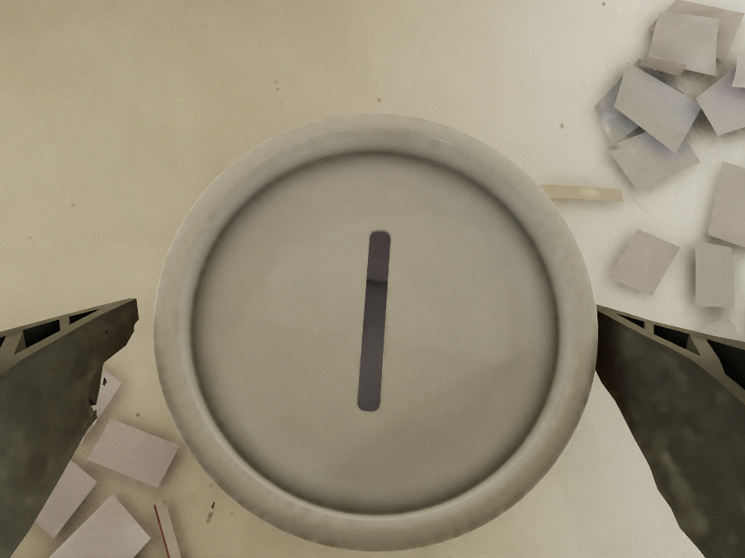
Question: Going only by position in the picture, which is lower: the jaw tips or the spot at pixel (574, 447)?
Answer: The spot at pixel (574, 447)

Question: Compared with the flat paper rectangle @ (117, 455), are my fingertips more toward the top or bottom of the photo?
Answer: Top

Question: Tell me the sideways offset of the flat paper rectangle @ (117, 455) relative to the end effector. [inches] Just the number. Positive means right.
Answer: -2.9

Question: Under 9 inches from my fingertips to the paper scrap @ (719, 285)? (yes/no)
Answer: Yes

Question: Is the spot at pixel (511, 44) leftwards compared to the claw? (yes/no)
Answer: No

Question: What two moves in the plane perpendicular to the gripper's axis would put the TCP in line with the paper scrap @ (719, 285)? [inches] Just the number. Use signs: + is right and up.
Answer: (4.7, -1.4)

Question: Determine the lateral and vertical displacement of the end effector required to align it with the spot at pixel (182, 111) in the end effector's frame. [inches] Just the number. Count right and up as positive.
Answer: (-2.5, 0.6)

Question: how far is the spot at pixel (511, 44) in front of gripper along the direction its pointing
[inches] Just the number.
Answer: 5.9

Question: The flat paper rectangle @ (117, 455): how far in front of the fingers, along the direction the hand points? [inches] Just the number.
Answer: 2.0

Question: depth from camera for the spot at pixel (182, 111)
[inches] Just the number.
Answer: 9.3

